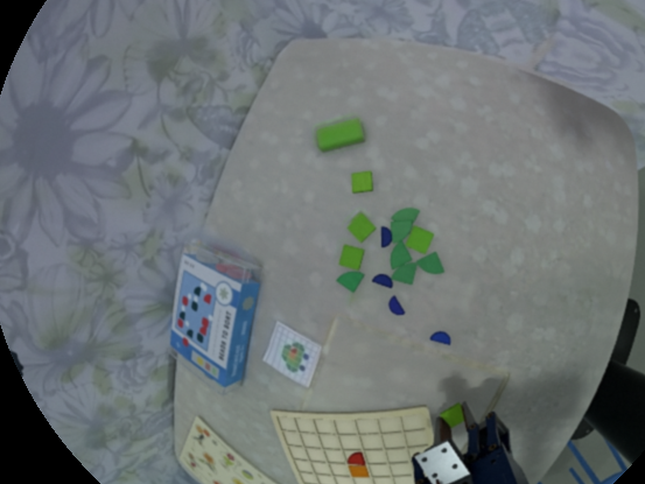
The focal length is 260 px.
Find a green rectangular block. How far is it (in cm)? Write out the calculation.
Pixel: (352, 127)
Edge pixels: (317, 141), (362, 129)
Apparent size = sqrt((362 - 317)^2 + (141 - 129)^2) = 47 px
Real size ≈ 6.3 cm
Distance from the camera = focal length * real size / apparent size = 260 * 6.3 / 47 = 34.9 cm
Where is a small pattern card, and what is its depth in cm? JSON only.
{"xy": [289, 345], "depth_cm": 29.9}
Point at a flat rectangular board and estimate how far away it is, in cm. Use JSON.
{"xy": [212, 446], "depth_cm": 28.4}
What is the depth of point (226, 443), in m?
0.28
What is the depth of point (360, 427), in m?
0.25
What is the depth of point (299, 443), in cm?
26.0
